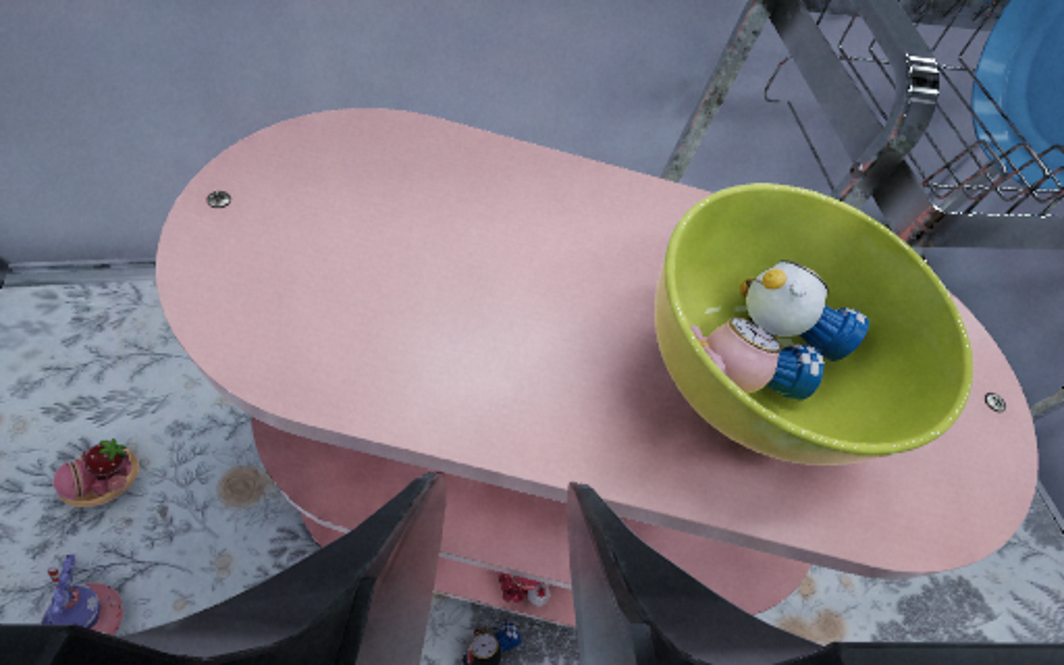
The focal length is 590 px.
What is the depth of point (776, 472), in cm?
23.8
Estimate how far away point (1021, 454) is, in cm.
26.3
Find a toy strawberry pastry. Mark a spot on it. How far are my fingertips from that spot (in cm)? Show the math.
Where the fingertips would meet: pixel (504, 474), depth ≈ 13.9 cm
Toy strawberry pastry: pixel (119, 472), depth ≈ 51.4 cm
Ahead = object depth − fingertip depth = 51.4 − 13.9 = 37.5 cm
Right of the fingertips ≈ -35.3 cm
Down from the fingertips ≈ 8.9 cm
Distance = √(ahead² + right² + down²) = √(37.5² + (-35.3)² + 8.9²) = 52.3 cm
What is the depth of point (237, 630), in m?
0.063
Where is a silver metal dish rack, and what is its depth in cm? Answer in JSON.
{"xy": [880, 167], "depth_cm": 35.2}
